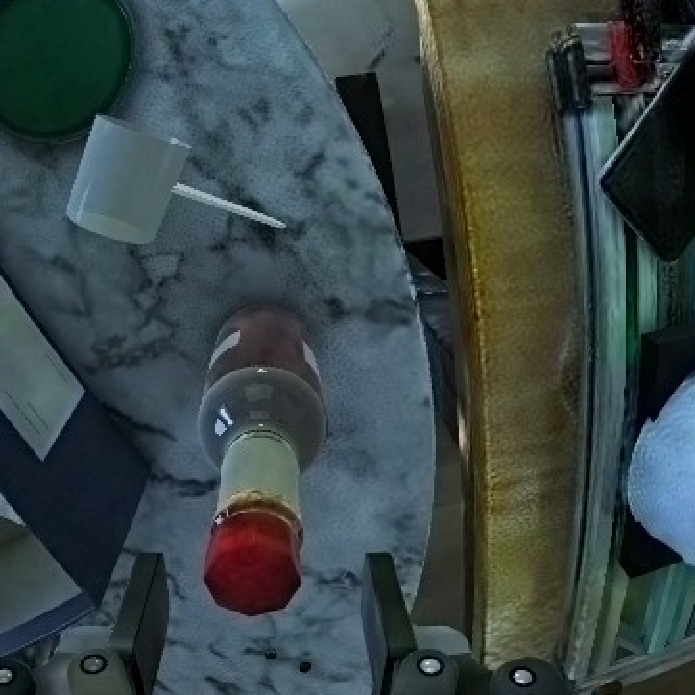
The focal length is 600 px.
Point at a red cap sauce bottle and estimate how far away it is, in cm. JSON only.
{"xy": [240, 409], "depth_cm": 20.7}
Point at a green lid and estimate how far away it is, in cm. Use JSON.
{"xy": [50, 91], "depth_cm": 26.0}
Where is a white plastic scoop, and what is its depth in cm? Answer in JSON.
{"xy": [127, 189], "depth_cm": 24.1}
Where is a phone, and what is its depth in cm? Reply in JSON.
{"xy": [663, 152], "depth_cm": 26.1}
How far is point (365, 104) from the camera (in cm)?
84.5
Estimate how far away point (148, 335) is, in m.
0.308
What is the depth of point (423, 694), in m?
0.099
